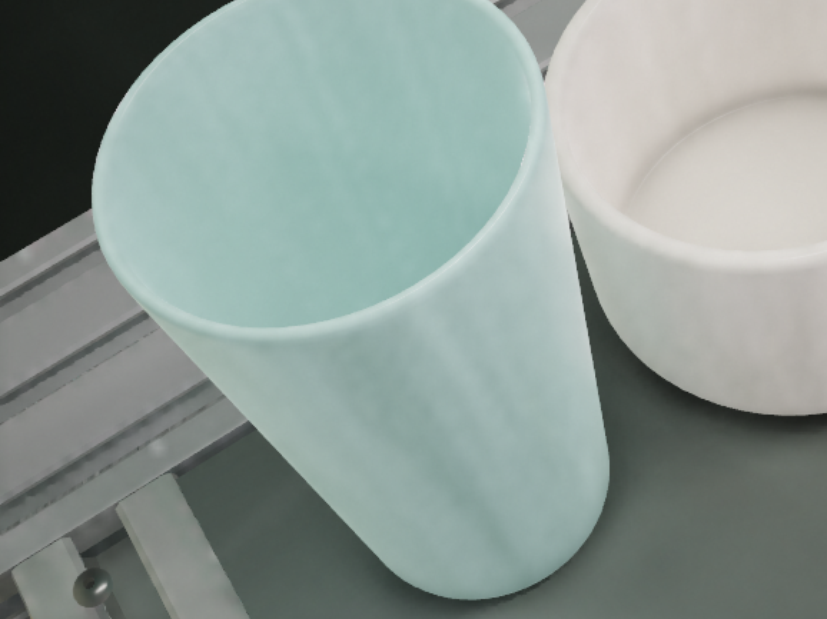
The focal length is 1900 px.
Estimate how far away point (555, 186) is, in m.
0.340
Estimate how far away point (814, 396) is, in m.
0.416
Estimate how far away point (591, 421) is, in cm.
39.8
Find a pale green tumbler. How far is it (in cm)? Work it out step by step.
Position in the image: (366, 115)
Endpoints: (246, 418), (552, 129)
Apparent size = √((552 − 246)² + (418 − 129)²) = 421 px
Physical size ≈ 7.8 cm
Distance from the camera = focal length × physical size / apparent size = 1900 × 7.8 / 421 = 35.2 cm
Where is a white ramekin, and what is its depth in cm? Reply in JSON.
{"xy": [813, 97], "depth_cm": 47.6}
